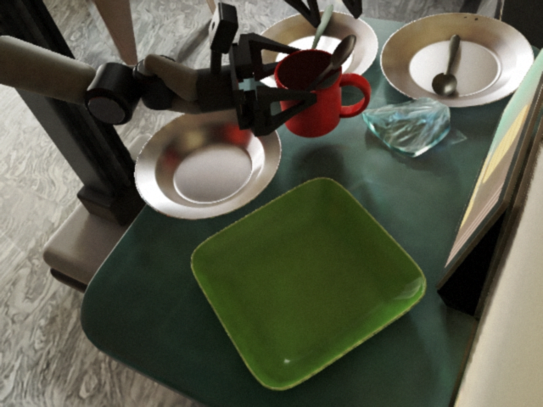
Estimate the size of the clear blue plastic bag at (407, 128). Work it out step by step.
Physical size ≈ 10.1 cm
Opposite edges: (376, 135), (449, 120)
Apparent size = √((449 - 376)² + (135 - 120)²) = 75 px
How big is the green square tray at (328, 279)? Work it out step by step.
Physical size ≈ 21.3 cm
Opposite edges: (224, 329), (384, 229)
Apparent size = √((384 - 224)² + (329 - 229)²) = 189 px
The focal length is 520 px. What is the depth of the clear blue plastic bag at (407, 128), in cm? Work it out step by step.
Distance = focal length × physical size / apparent size = 520 × 10.1 / 75 = 70.0 cm
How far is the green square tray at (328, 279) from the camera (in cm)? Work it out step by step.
Distance = focal length × physical size / apparent size = 520 × 21.3 / 189 = 58.6 cm
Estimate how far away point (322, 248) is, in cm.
63.7
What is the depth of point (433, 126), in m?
0.690
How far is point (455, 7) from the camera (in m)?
1.967
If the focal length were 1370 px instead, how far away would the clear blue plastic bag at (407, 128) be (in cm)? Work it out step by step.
Distance = focal length × physical size / apparent size = 1370 × 10.1 / 75 = 184.5 cm
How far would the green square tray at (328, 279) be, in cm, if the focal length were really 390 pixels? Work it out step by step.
Distance = focal length × physical size / apparent size = 390 × 21.3 / 189 = 44.0 cm
